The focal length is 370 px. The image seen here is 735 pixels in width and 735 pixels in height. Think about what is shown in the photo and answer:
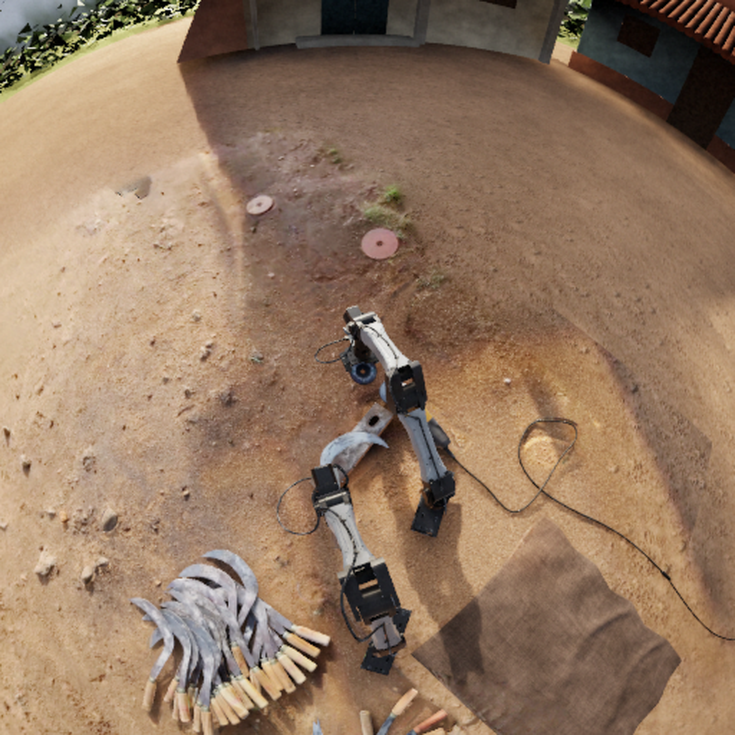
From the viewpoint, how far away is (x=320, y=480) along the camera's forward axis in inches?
34.10

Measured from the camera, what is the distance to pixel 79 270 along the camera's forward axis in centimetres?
154.9

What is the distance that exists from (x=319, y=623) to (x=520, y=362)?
1.142 meters

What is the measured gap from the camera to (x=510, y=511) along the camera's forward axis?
108.3 cm

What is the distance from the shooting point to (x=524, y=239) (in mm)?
1715

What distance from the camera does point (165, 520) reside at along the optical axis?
1.015 meters

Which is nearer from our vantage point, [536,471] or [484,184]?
[536,471]

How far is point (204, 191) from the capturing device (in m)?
1.871

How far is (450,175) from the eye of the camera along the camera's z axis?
198.4cm

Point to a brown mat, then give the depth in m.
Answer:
(539, 622), 0.895 m

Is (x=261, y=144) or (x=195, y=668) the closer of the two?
(x=195, y=668)

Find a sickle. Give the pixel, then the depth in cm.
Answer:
[175,626], 81.3 cm

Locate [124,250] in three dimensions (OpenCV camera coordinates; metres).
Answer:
(-1.273, -0.612, 1.610)

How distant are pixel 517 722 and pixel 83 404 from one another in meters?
1.909

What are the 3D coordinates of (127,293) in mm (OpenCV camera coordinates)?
(-1108, -341, 1460)

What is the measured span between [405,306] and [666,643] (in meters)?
1.719

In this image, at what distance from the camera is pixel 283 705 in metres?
0.752

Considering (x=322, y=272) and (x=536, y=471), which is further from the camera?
(x=322, y=272)

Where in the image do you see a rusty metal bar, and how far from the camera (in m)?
(384, 417), 1.205 m

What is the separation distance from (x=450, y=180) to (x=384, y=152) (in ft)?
1.636
